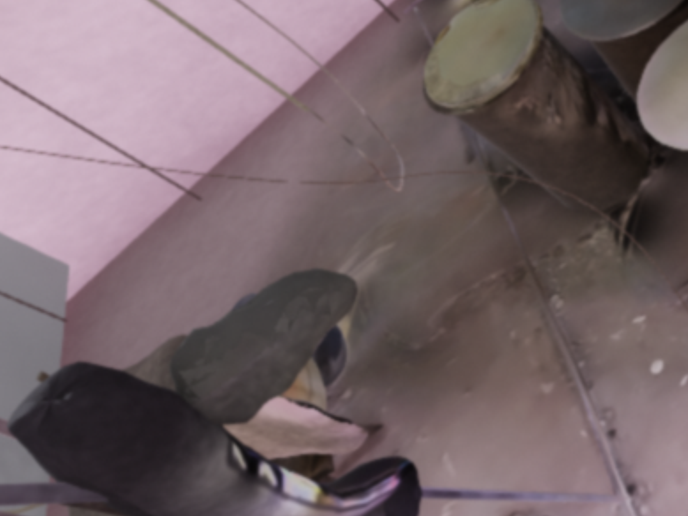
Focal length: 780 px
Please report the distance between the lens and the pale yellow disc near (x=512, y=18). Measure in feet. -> 7.6 ft
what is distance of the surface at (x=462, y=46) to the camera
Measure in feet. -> 7.9 ft
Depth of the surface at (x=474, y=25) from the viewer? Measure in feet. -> 7.9 ft
